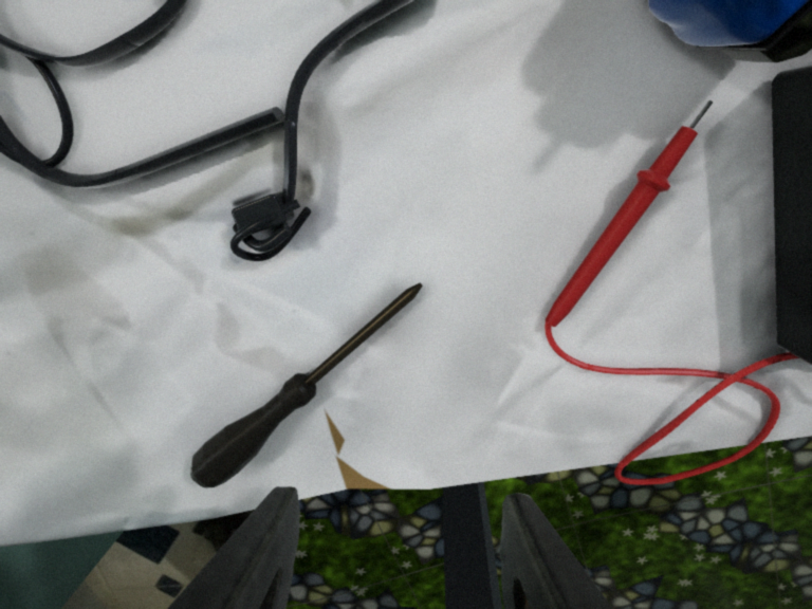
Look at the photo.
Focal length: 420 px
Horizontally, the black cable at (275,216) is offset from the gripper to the left.
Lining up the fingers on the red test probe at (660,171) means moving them 10.0 cm right and 5.4 cm up.
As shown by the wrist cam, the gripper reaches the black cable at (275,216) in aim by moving up.
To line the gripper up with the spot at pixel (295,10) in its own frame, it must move 11.1 cm up.
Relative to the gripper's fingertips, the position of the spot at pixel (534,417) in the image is higher.
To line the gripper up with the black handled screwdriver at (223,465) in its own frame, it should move 9.6 cm left and 9.2 cm down.
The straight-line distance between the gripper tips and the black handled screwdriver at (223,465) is 16.1 cm.
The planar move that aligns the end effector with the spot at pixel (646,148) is 9.9 cm right and 6.1 cm up.
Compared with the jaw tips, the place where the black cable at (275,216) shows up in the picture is higher.
